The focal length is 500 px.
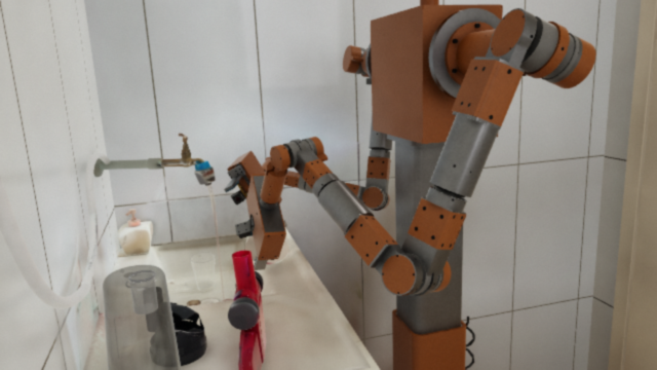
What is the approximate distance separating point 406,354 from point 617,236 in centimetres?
115.6

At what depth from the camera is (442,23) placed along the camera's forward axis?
89.7cm

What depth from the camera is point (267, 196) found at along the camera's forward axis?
95.3 centimetres

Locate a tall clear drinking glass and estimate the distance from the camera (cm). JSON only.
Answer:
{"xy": [204, 262], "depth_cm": 140.4}

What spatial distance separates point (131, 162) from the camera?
46.82 inches

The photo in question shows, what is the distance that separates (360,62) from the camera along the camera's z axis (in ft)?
4.51

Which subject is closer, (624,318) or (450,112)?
(450,112)

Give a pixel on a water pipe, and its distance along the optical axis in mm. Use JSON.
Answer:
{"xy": [166, 162], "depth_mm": 1182}

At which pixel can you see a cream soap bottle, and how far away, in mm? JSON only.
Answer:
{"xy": [138, 245], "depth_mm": 1418}

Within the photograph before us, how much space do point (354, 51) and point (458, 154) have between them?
731 mm

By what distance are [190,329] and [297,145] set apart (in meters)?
0.40

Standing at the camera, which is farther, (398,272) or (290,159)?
(290,159)

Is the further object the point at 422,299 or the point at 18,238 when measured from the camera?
the point at 422,299

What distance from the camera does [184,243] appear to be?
155.5 centimetres

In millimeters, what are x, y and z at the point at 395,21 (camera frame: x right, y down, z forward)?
(140, -340, 1030)

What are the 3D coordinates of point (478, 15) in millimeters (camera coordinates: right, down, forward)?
(275, -308, 906)

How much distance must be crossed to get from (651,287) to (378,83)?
131.4 cm

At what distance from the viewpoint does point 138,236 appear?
140.9 cm

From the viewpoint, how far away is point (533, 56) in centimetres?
70.6

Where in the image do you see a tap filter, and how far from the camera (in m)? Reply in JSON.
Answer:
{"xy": [201, 171], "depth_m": 1.167}

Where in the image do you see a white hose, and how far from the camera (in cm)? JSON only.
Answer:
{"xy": [35, 278], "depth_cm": 49.1}

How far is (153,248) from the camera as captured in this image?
59.86 inches

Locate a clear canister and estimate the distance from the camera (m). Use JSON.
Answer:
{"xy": [131, 290], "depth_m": 0.734}
